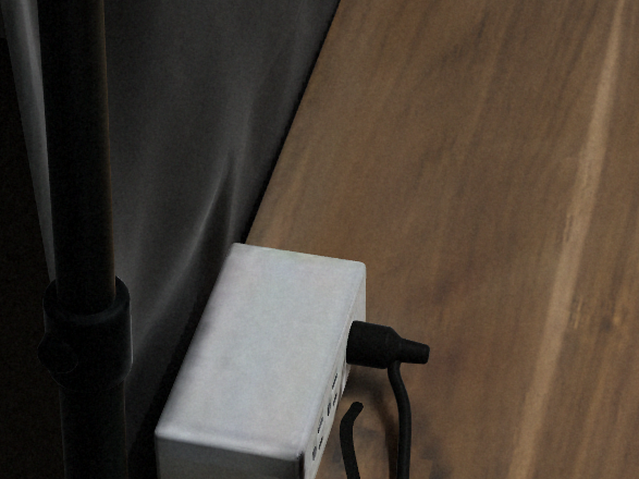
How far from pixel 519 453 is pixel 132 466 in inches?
7.46

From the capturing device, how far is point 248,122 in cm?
110.2

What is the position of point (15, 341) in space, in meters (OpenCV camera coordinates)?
(-0.335, 0.112, 2.322)

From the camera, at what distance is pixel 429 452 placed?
103.0 cm

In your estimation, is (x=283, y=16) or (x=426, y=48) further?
(x=426, y=48)

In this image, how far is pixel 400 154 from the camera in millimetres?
1203

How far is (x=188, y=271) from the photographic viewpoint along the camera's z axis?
104.8 centimetres

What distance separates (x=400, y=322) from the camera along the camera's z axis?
1.099 m

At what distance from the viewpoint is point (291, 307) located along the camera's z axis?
40.83 inches

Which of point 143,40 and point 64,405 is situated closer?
point 64,405

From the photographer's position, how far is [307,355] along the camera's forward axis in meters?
1.012

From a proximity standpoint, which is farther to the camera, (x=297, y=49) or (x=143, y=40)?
(x=297, y=49)

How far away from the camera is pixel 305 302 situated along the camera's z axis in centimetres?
104.0

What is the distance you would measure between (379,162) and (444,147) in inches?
1.60

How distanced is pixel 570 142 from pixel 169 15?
429 millimetres

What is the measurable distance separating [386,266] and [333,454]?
0.141 m

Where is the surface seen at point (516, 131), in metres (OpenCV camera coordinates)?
(0.114, -0.063, 1.221)
